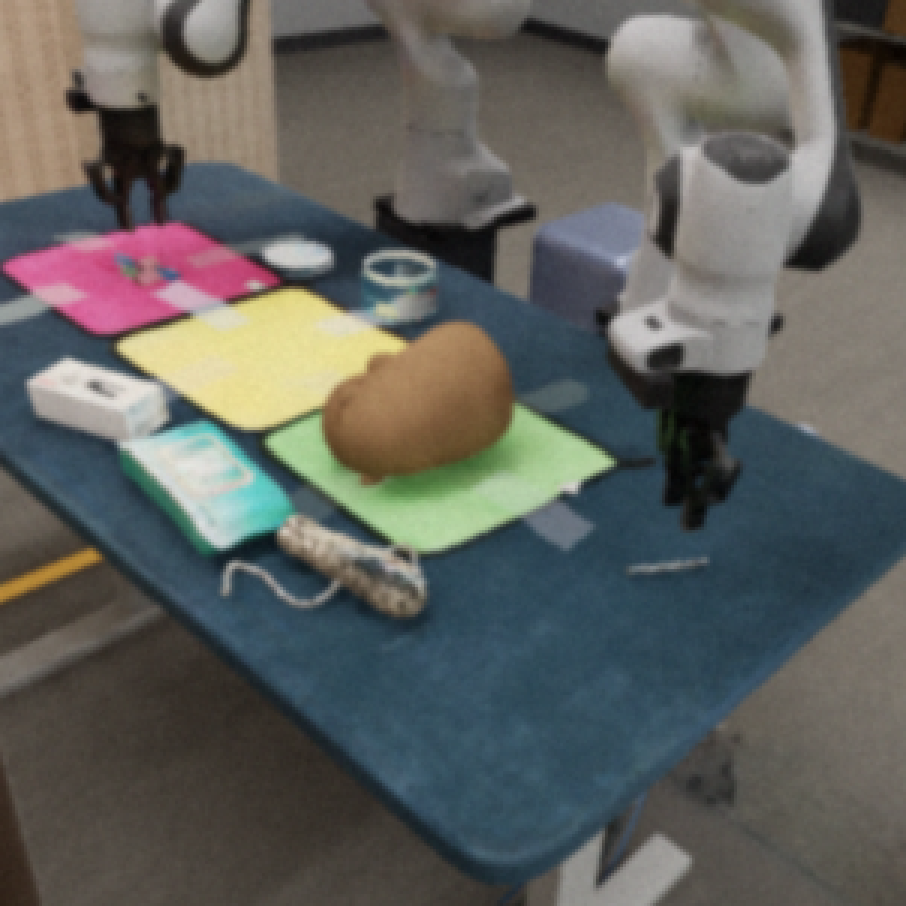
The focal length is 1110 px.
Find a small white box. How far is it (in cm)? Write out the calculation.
Location: (76, 389)
Edges: (30, 381), (164, 421)
Size in the image = √((164 − 30)² + (421 − 381)²) = 140 px
True size ≈ 14.4 cm
Depth = focal length × true size ÷ size in the image = 1110 × 14.4 ÷ 140 = 114.2 cm
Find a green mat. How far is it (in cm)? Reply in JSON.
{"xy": [459, 519], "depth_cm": 111.7}
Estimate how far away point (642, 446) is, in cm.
126.7
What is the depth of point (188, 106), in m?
2.369
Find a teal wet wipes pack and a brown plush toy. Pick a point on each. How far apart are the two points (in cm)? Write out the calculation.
Teal wet wipes pack: at (200, 489), depth ≈ 105.2 cm
Brown plush toy: at (422, 413), depth ≈ 111.6 cm
Gap in the image plane ≈ 21.7 cm
Depth gap = 111.6 − 105.2 = 6.4 cm
Total distance = √(gap in the image plane² + depth gap²) = √(21.7² + 6.4²) = 22.6 cm
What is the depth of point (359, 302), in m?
1.520
